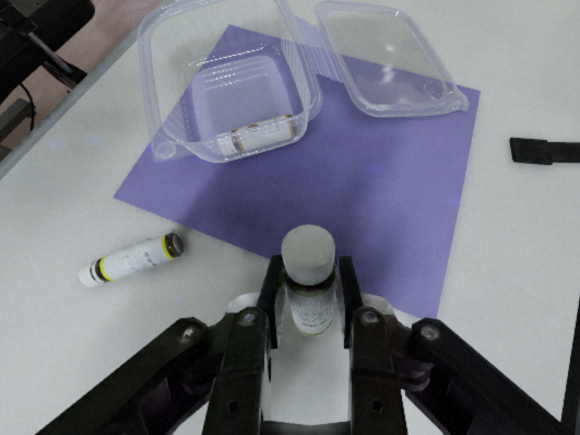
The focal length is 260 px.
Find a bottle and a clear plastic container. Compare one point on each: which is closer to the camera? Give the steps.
Bottle: at (316, 297), depth ~ 11.1 cm
Clear plastic container: at (249, 55), depth ~ 32.0 cm
Comparison: 11.1 < 32.0
Answer: bottle
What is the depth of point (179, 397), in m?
0.085
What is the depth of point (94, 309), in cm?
22.7
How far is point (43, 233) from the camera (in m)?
0.251
